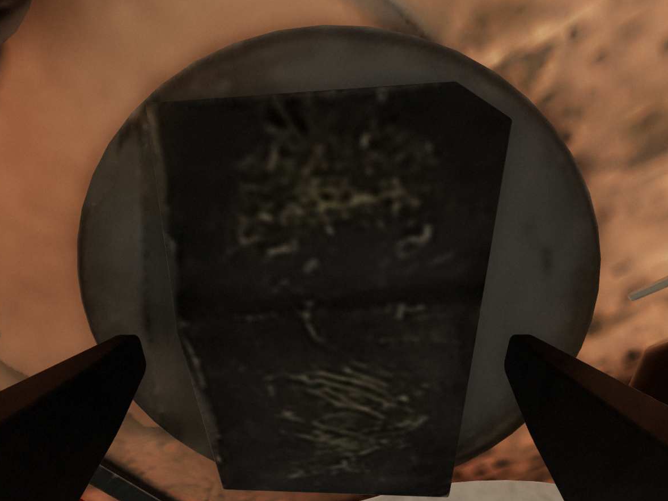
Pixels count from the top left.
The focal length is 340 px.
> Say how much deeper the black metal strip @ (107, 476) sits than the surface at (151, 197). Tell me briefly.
48 mm behind.
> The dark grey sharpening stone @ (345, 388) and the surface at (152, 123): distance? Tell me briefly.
It's about 71 mm.
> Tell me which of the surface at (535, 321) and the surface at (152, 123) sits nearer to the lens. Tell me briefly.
That's the surface at (152, 123).
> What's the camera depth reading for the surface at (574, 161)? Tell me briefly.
It's roughly 73 mm from the lens.
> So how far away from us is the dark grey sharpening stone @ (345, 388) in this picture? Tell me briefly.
I'd say 83 mm.
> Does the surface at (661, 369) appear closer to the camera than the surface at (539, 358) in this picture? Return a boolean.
false
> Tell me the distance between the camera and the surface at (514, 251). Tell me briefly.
80 mm or so.
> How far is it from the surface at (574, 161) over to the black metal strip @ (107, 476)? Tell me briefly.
Somewhere around 179 mm.
